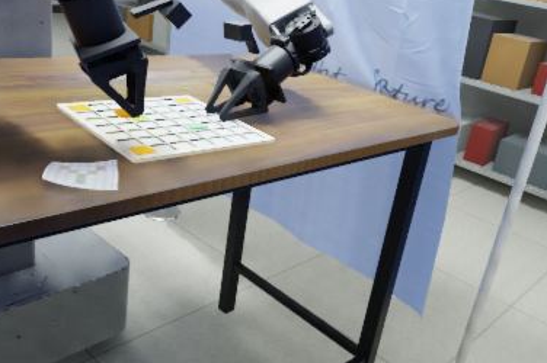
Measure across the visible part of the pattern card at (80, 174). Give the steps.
Actual size ~ 7.7 cm
Edge pixels: (42, 174), (117, 174)
Apparent size = 117 - 42 = 75 px
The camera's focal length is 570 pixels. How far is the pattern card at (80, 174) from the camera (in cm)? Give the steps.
Distance = focal length * actual size / apparent size = 570 * 7.7 / 75 = 58.5 cm
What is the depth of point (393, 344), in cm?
163.5
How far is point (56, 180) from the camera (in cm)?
58.7
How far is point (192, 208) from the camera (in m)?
2.238
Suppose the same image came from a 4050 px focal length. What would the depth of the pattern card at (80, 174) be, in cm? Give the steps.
Distance = focal length * actual size / apparent size = 4050 * 7.7 / 75 = 415.8 cm
